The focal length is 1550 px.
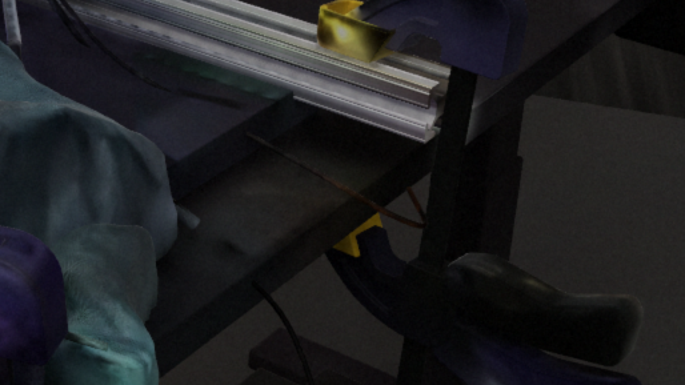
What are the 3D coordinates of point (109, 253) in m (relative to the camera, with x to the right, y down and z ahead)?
(-0.076, 0.020, 0.504)

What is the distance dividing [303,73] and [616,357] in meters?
0.178

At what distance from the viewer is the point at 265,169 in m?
0.639

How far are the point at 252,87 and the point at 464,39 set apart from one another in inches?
3.98

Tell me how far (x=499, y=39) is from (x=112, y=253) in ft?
0.620

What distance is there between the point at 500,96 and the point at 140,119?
0.180 m

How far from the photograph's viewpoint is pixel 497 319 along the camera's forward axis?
64.2 centimetres

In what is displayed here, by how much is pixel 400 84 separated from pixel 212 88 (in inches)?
3.32

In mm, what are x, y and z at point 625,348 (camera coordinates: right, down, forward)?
(111, 61, 616)

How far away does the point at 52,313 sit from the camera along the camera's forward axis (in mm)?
432

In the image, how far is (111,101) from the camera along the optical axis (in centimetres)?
64.6

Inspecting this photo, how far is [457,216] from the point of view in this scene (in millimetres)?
1531

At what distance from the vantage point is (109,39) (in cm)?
70.1

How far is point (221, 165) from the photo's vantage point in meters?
0.634

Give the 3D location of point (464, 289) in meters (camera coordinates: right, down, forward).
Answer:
(0.051, 0.041, 0.648)

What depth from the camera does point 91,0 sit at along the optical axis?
719 mm

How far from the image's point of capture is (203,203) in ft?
2.010
